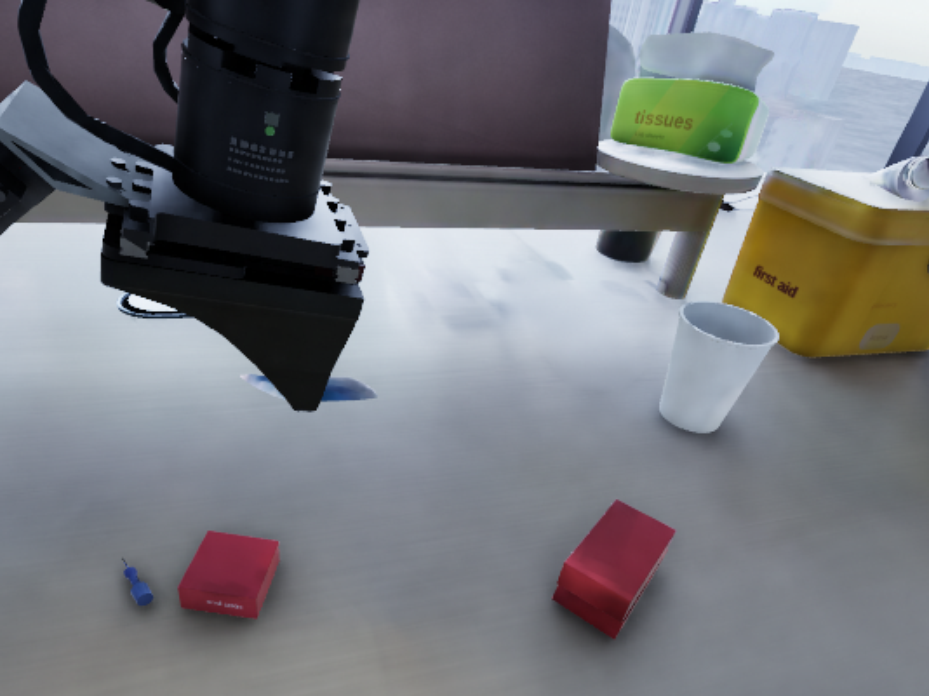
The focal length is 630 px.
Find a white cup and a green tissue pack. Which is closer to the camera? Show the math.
White cup: pixel (695, 387), depth ≈ 49.5 cm
Green tissue pack: pixel (682, 122), depth ≈ 63.8 cm
Depths: 49.5 < 63.8
Closer: white cup
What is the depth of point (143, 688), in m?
0.289
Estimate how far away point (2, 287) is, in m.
0.570
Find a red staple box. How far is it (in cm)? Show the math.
Location: (621, 554)
Endpoints: (584, 536), (649, 577)
Apparent span = √((649 - 584)² + (577 - 536)²) = 77 px
True span ≈ 4.0 cm
Depth = focal length · true span / apparent span = 630 · 4.0 / 77 = 32.7 cm
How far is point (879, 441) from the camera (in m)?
0.550
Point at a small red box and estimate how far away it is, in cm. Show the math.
Location: (230, 576)
Endpoints: (187, 567), (271, 580)
Apparent span = √((271 - 187)² + (580 - 567)²) = 85 px
True span ≈ 4.3 cm
Depth = focal length · true span / apparent span = 630 · 4.3 / 85 = 31.9 cm
